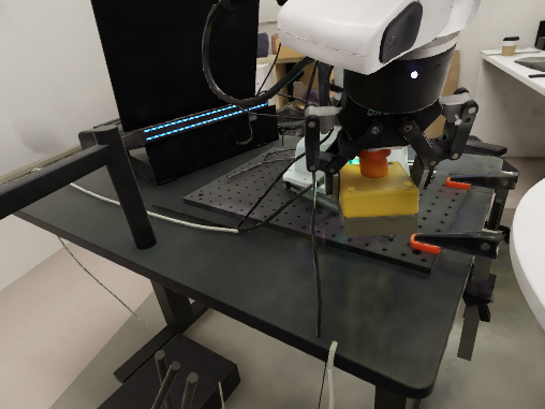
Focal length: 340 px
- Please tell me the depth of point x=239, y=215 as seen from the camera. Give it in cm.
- Around 58.1 centimetres.
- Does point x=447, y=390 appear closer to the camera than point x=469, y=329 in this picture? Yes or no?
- No.
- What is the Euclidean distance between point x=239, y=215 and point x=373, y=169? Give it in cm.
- Around 29.9 centimetres.
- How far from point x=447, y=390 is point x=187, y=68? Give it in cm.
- Around 116.8 centimetres.
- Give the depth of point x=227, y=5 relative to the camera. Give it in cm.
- Around 26.7 centimetres.
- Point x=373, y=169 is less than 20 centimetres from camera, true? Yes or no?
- No.
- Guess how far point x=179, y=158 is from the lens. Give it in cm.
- Around 77.2 centimetres.
